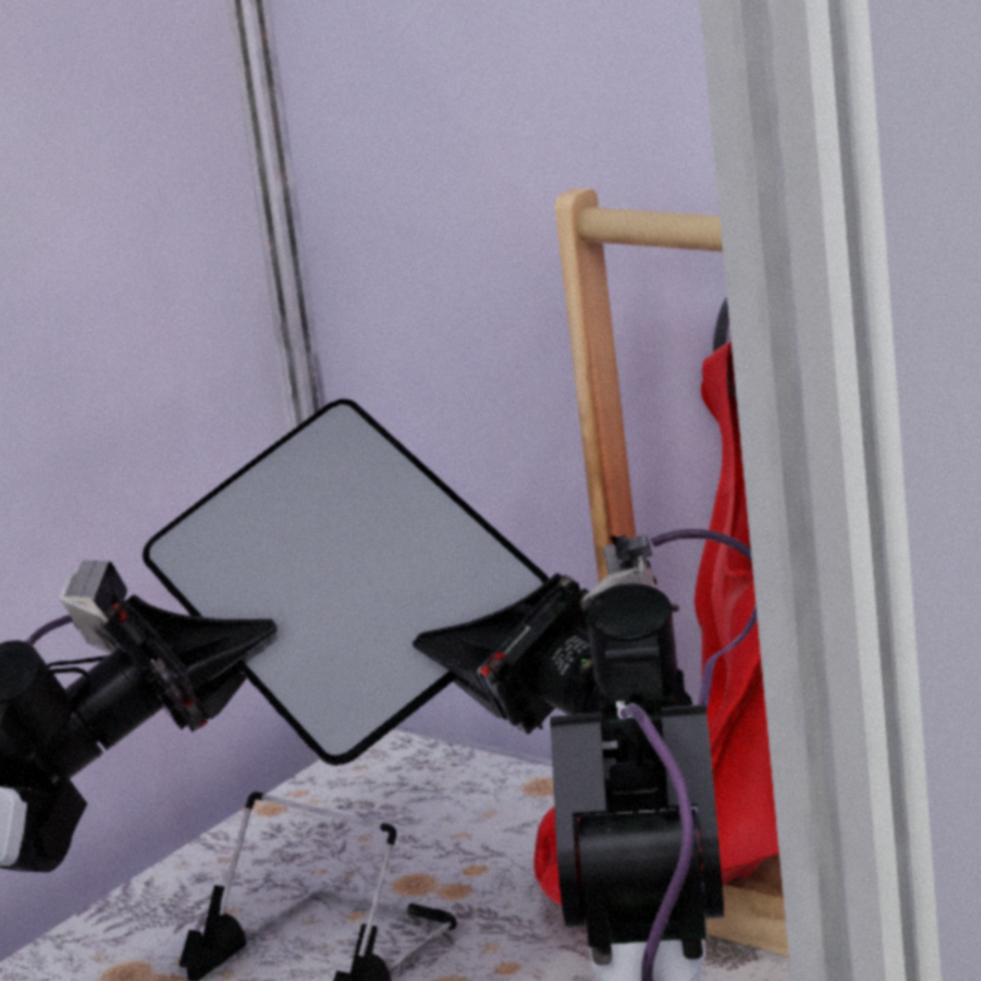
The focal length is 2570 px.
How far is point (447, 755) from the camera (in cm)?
249.0
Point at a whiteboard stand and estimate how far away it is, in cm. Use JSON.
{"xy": [204, 959], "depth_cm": 213.9}
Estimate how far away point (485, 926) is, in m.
2.165
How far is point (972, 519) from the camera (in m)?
0.937
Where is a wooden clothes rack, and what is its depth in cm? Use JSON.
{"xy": [598, 417], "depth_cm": 214.5}
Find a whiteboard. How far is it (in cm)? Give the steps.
Pixel: (301, 537)
Endpoints: (237, 667), (443, 482)
Apparent size = sqrt((443 - 237)**2 + (667 - 482)**2) = 277 px
Actual size ~ 21.4 cm
Depth = focal length * actual size / apparent size = 2570 * 21.4 / 277 = 198.5 cm
